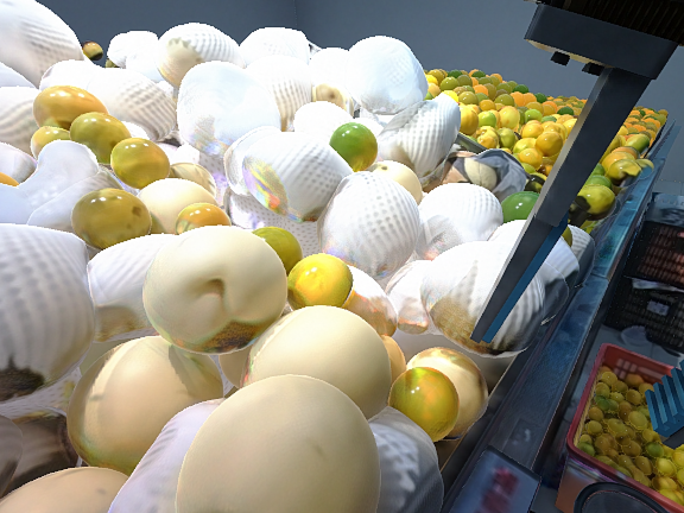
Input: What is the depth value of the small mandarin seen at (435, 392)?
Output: ~21.3cm.
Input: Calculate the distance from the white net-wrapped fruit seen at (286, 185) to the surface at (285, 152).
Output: ~2.9cm.
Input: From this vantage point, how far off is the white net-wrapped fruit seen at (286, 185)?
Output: ~30.0cm.
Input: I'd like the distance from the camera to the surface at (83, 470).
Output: ~19.5cm.
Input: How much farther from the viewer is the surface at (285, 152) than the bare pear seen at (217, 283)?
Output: ~10.4cm.
